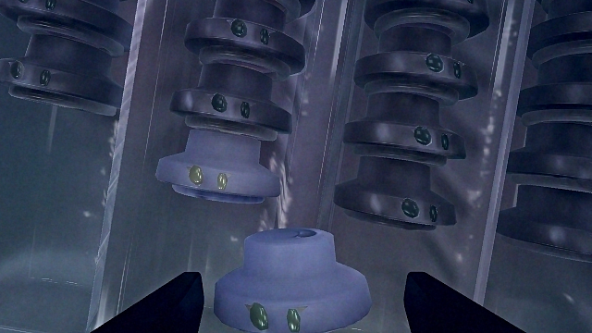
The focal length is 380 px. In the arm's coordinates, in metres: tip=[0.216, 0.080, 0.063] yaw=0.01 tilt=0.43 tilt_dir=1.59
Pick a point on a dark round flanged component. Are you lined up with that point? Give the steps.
Dark round flanged component: pixel (44, 65)
Where the gripper would land: (302, 261)
Offset right in the picture: about -0.073 m
Offset up in the picture: about 0.058 m
Picture right, in the arm's axes = (cos(yaw), sin(yaw)) = (cos(0.01), sin(0.01)) = (1.000, 0.010)
Picture up, in the arm's axes = (-sin(yaw), cos(yaw)) = (-0.010, 1.000)
Move = offset right * picture right + offset up * picture up = -0.073 * (1.000, 0.010) + 0.058 * (-0.010, 1.000) = (-0.074, 0.057) m
Target = tip + move = (0.216, 0.080) + (-0.074, 0.057) = (0.142, 0.137) m
Length of the move = sqrt((-0.074)^2 + 0.057^2) = 0.093 m
Lined up (within 0.02 m)? 0.093 >= 0.02, so no
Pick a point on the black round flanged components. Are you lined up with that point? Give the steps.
Black round flanged components: pixel (408, 206)
Where the gripper would land: (302, 261)
Offset right in the picture: about 0.028 m
Offset up in the picture: about 0.018 m
Picture right, in the arm's axes = (cos(yaw), sin(yaw)) = (cos(0.01), sin(0.01)) = (1.000, 0.010)
Picture up, in the arm's axes = (-sin(yaw), cos(yaw)) = (-0.010, 1.000)
Move = offset right * picture right + offset up * picture up = 0.028 * (1.000, 0.010) + 0.018 * (-0.010, 1.000) = (0.028, 0.018) m
Target = tip + move = (0.216, 0.080) + (0.028, 0.018) = (0.244, 0.098) m
Length of the move = sqrt(0.028^2 + 0.018^2) = 0.033 m
Lined up (within 0.02 m)? 0.033 >= 0.02, so no
